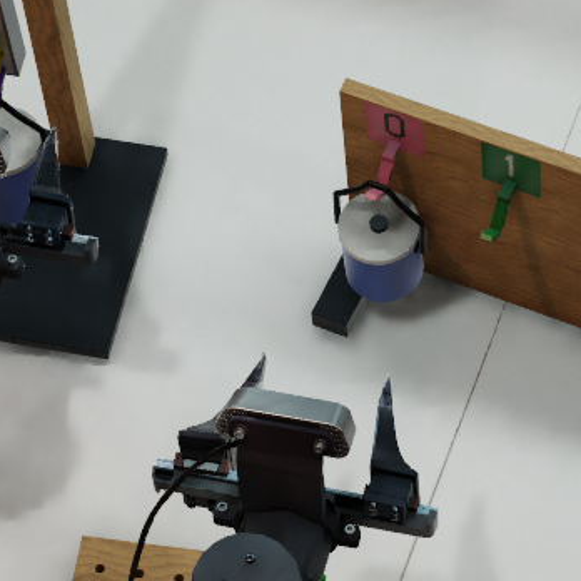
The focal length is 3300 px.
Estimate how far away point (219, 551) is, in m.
1.855
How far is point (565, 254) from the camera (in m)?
2.141
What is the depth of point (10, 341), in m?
2.252
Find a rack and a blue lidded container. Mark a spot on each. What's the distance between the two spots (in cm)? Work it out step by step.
Rack: at (508, 201), depth ≈ 209.3 cm
Blue lidded container: at (399, 241), depth ≈ 215.4 cm
Gap in the image plane ≈ 6.9 cm
Depth gap = 215.4 - 209.3 = 6.1 cm
Straight-line distance = sqrt(gap in the image plane^2 + depth gap^2) = sqrt(6.9^2 + 6.1^2) = 9.2 cm
